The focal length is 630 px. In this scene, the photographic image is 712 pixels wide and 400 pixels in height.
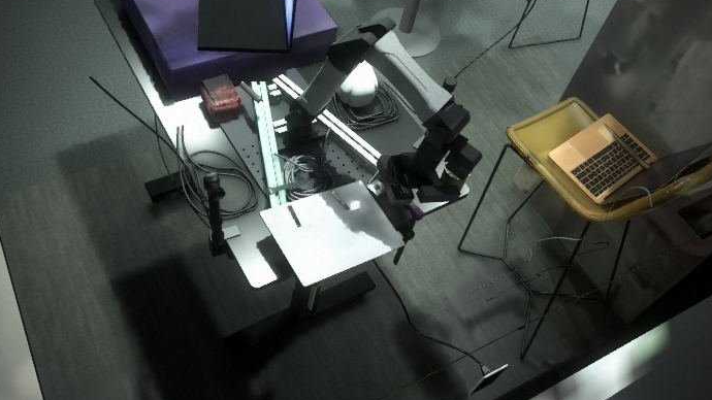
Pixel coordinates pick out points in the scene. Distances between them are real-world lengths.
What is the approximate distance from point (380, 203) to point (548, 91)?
193.7 centimetres

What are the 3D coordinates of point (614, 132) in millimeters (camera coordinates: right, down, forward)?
(800, -210, 1970)

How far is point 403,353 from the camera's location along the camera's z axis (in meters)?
2.275

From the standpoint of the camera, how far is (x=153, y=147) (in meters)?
2.632

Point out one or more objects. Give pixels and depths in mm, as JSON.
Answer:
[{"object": "small white board", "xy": [336, 245], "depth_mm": 1419}, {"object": "grey cable coil", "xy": [312, 161], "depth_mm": 1560}, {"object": "red box", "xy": [227, 98], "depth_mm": 1570}, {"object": "dark cable coil", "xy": [392, 107], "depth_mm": 1739}, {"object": "gold laptop", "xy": [586, 165], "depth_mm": 1885}, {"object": "yellow chair", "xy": [571, 117], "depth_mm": 2014}]

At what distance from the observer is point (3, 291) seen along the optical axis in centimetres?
218.5

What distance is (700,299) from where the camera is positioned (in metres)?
2.591

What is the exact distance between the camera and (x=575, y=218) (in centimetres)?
252.6

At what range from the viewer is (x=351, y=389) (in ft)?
7.126

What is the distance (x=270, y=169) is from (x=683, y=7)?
4.210 ft

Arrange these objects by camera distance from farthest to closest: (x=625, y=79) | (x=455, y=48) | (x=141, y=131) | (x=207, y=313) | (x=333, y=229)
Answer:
(x=455, y=48), (x=141, y=131), (x=207, y=313), (x=625, y=79), (x=333, y=229)

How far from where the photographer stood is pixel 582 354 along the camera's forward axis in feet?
7.793

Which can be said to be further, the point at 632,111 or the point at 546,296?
the point at 546,296

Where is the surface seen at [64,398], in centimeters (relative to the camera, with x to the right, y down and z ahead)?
(-93.8, 63.9, 201.7)

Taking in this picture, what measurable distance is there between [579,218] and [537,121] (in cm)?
69.5

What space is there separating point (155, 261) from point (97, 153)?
0.581 m

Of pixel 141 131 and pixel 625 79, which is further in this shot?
pixel 141 131

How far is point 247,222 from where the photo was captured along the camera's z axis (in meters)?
1.467
